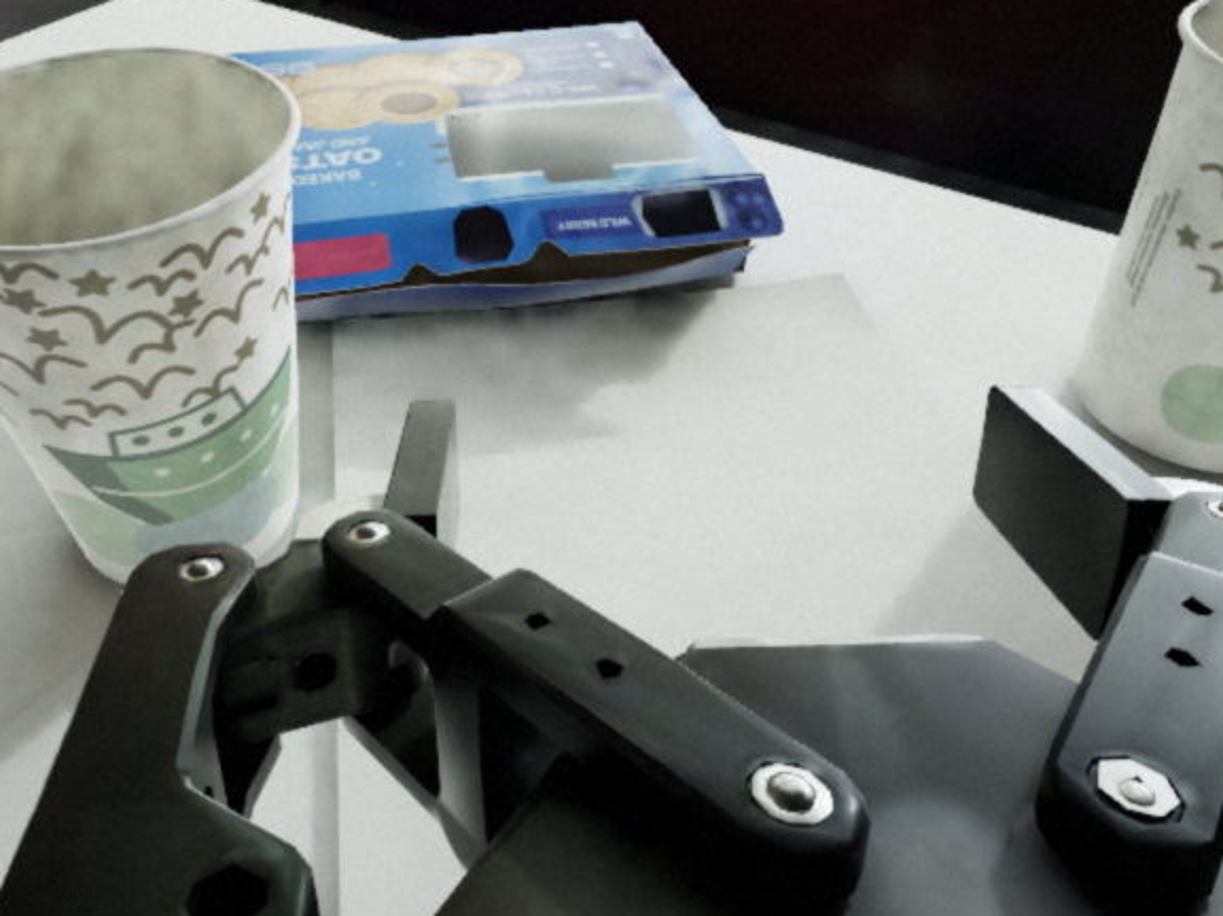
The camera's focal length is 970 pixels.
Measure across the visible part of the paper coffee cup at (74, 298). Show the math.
True size ~ 11.7 cm
Edge pixels: (74, 53), (74, 538)
Apparent size = 538 - 53 = 485 px
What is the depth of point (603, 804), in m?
0.080
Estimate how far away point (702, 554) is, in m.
0.257
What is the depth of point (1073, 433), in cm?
13.8
